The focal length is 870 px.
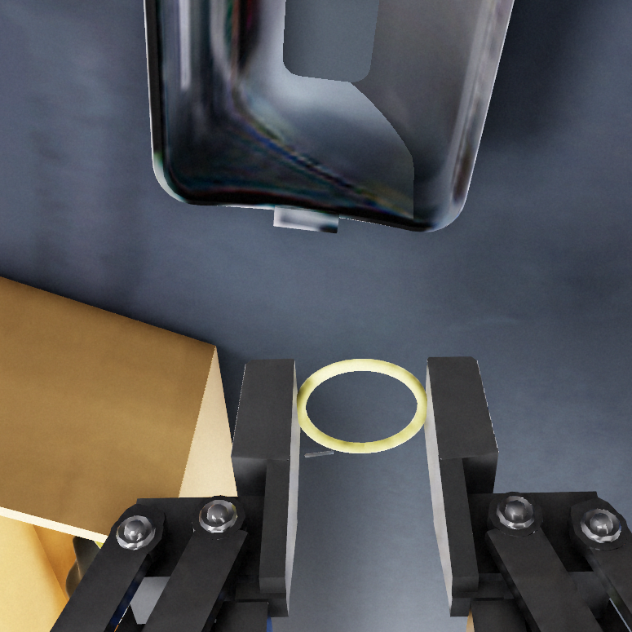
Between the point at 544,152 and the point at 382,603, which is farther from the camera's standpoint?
the point at 382,603

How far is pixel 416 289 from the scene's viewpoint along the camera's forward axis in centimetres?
17.7

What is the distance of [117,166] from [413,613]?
0.168 metres

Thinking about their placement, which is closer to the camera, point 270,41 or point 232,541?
point 232,541

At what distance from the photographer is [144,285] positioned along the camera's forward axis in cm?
18.3

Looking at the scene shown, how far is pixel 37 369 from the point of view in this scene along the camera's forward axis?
171mm

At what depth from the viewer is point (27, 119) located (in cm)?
15.8

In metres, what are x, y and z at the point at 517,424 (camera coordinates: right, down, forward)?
(0.047, 0.025, 0.202)

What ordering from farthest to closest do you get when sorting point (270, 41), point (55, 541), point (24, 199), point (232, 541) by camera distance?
point (55, 541), point (24, 199), point (270, 41), point (232, 541)

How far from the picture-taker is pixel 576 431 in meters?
0.202

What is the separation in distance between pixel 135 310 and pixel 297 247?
1.58 inches

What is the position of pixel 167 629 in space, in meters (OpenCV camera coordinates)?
(-0.017, 0.035, 0.098)

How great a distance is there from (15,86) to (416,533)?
0.151 metres

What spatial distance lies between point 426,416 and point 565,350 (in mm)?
64

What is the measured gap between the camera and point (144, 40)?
14.6cm

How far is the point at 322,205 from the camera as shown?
13.5cm

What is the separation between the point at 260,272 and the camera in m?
0.178
